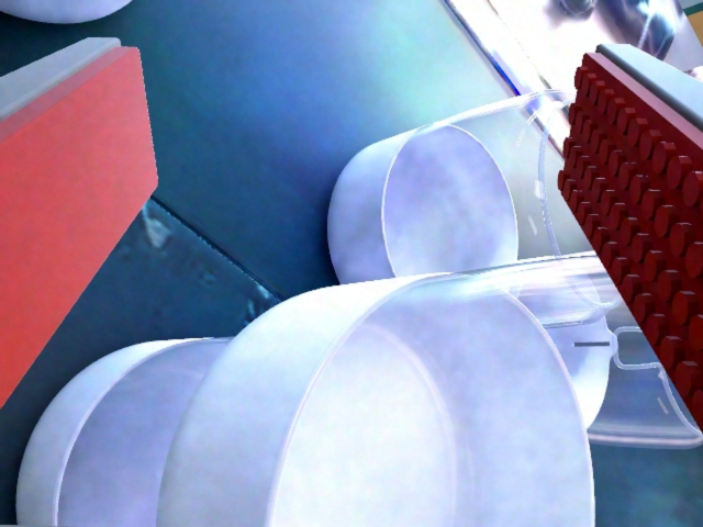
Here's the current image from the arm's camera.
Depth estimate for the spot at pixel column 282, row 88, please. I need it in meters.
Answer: 0.549 m
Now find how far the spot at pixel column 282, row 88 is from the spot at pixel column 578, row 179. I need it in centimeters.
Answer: 47.9 cm
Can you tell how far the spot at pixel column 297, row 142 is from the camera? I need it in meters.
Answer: 0.553 m
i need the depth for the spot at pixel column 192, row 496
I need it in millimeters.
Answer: 208 mm
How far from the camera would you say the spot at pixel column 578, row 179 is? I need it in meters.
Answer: 0.097 m
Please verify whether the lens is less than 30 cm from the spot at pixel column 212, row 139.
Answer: no
